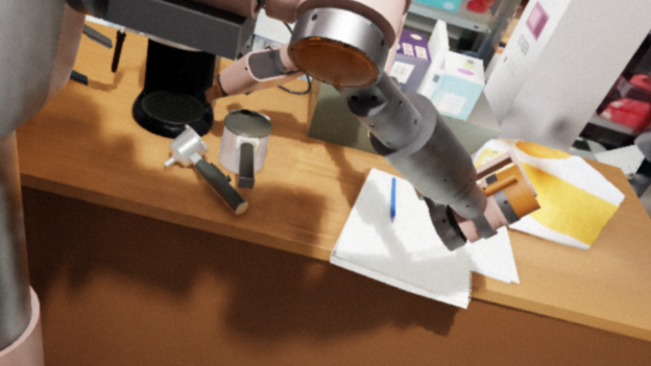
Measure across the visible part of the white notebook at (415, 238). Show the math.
Actual size ≈ 23.2 cm
Opposite edges: (349, 214), (472, 259)
Apparent size = √((472 - 349)² + (259 - 214)²) = 131 px
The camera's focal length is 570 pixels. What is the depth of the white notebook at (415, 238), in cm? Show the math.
Distance from the camera = focal length · actual size / apparent size = 570 · 23.2 / 131 = 100.9 cm
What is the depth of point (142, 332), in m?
1.171
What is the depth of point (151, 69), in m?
1.102
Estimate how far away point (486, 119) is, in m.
1.189
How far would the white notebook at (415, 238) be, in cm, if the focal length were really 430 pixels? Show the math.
Distance from the camera = focal length · actual size / apparent size = 430 · 23.2 / 131 = 76.2 cm
